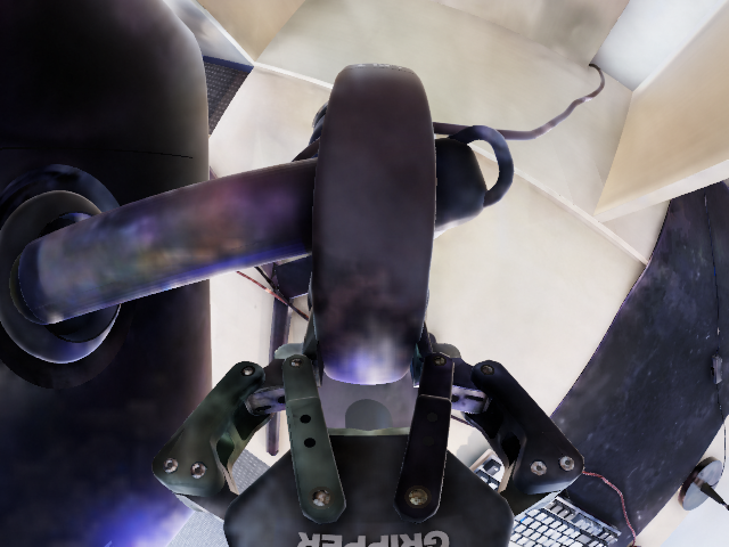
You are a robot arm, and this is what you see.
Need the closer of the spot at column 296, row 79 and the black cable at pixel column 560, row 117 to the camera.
The closer one is the black cable at pixel column 560, row 117.
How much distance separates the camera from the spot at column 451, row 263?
40.8 centimeters.
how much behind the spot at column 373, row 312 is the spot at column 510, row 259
Approximately 27.3 centimeters.
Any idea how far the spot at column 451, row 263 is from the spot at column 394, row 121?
approx 31.6 centimeters
